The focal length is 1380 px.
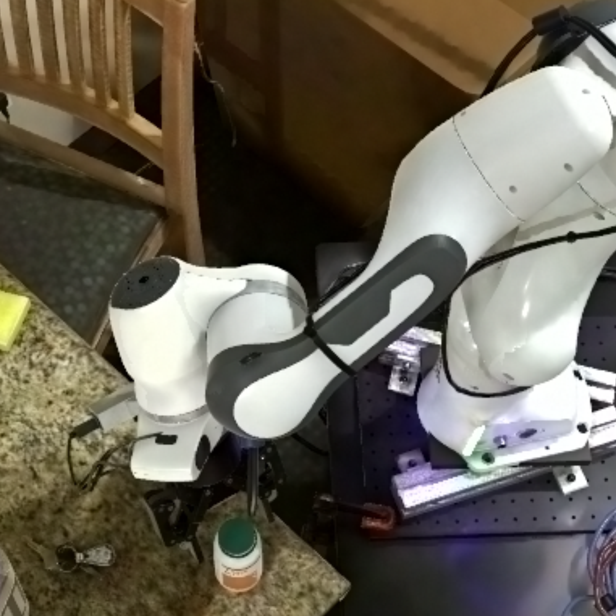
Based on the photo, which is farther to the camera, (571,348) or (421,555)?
(421,555)

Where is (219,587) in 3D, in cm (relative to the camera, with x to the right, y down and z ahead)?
(-9.7, 30.5, 151.9)

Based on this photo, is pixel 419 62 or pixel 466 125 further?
pixel 419 62

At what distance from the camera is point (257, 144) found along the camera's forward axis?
9.637 feet

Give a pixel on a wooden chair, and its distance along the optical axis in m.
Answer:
(10,170), 2.183 m

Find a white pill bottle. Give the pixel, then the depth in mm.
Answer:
[230,576], 1472 mm

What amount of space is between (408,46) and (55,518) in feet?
3.488

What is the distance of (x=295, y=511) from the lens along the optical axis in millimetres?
2572

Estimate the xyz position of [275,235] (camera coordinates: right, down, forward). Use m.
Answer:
(-0.067, -0.151, 2.872)

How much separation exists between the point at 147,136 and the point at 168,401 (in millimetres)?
901

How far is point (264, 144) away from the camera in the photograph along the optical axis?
2.912m

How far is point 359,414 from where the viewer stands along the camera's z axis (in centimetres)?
186.6

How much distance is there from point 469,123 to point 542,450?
0.716 m

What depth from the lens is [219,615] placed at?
4.933 feet

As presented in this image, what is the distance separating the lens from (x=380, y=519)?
5.843ft

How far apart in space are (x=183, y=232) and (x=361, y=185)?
0.581 metres

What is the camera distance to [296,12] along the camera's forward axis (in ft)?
7.914

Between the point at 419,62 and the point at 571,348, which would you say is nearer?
the point at 571,348

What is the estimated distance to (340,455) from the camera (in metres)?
1.846
